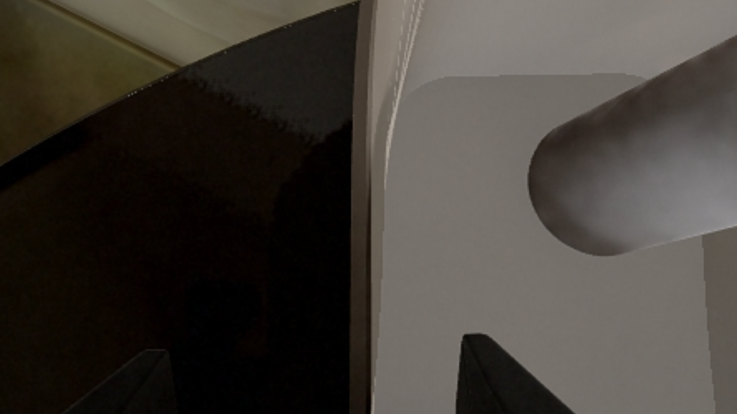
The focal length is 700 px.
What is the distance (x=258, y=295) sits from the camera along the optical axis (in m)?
0.213

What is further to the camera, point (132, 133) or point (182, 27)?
point (182, 27)

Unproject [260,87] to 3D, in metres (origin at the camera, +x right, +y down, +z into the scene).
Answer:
(-0.035, -0.039, 0.222)

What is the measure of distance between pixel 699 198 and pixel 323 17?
12.9cm

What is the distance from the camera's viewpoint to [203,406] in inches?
8.12

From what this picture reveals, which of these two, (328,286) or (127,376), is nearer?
(127,376)

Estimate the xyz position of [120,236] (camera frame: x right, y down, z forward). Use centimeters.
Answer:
(-7.4, 0.9, 20.8)

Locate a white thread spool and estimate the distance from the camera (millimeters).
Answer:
(689,168), 155 millimeters

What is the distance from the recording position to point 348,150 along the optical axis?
0.225 m

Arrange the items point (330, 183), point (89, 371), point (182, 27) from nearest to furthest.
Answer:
point (89, 371), point (330, 183), point (182, 27)

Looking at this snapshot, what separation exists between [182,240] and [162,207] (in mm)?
12

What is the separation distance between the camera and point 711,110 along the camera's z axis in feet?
0.473

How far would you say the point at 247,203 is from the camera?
0.710ft

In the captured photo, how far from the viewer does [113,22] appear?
95.7 cm

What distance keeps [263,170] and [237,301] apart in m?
0.041

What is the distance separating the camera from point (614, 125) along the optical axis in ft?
0.589

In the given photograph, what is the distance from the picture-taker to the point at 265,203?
0.217 m
